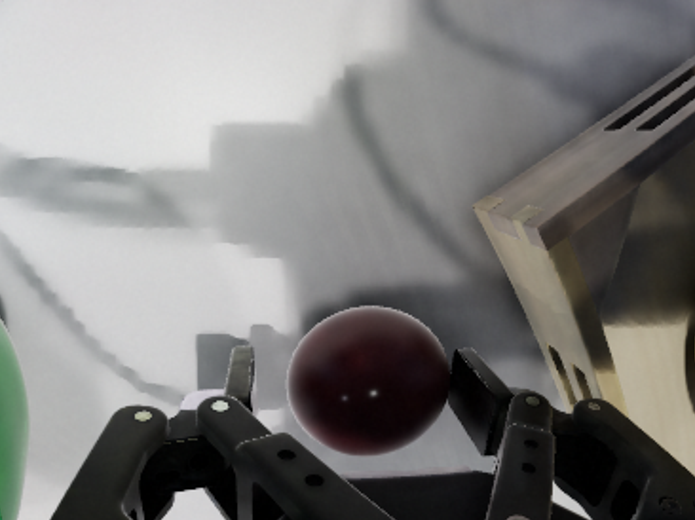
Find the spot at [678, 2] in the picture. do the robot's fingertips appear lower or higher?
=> lower
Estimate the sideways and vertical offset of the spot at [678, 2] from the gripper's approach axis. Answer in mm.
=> right 162 mm, up 163 mm
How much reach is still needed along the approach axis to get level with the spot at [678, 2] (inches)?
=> around 0.8 in
